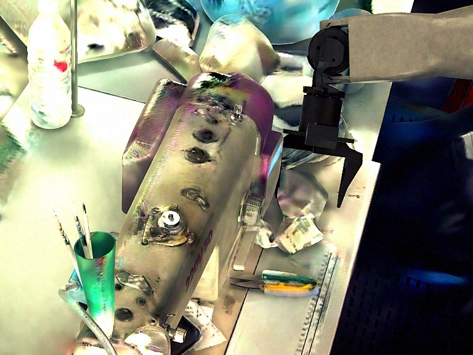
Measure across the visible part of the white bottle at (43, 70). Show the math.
Actual span ≈ 6.2 cm
Opposite edges: (28, 70), (70, 70)
Apparent span = 70 - 28 = 42 px
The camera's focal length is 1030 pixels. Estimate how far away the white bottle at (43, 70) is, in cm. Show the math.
Depth = focal length · actual span / apparent span = 1030 · 6.2 / 42 = 152.0 cm
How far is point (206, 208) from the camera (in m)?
1.179
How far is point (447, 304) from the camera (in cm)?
167.9
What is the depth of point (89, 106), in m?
1.636
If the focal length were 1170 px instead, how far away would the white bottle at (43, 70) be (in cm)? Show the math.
Depth = focal length · actual span / apparent span = 1170 · 6.2 / 42 = 172.7 cm
